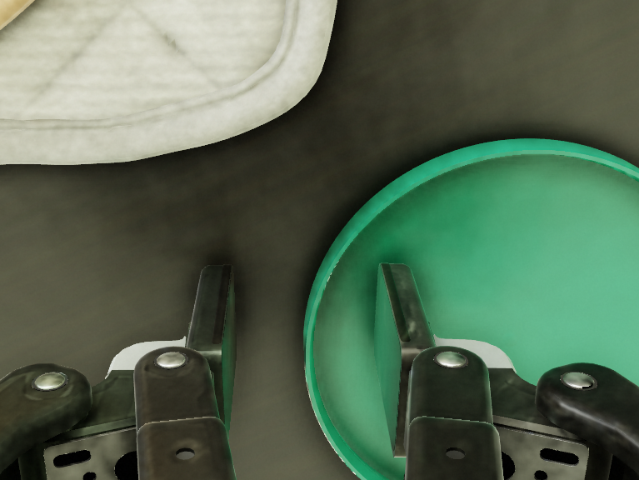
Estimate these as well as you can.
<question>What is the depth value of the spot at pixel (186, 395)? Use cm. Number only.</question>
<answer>13.6</answer>
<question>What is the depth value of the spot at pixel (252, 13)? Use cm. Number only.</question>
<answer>15.8</answer>
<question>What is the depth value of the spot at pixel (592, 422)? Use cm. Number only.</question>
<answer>13.5</answer>
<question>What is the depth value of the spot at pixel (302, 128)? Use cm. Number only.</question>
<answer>18.3</answer>
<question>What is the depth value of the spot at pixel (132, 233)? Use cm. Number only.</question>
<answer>18.9</answer>
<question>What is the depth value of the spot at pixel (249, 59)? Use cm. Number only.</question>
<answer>16.1</answer>
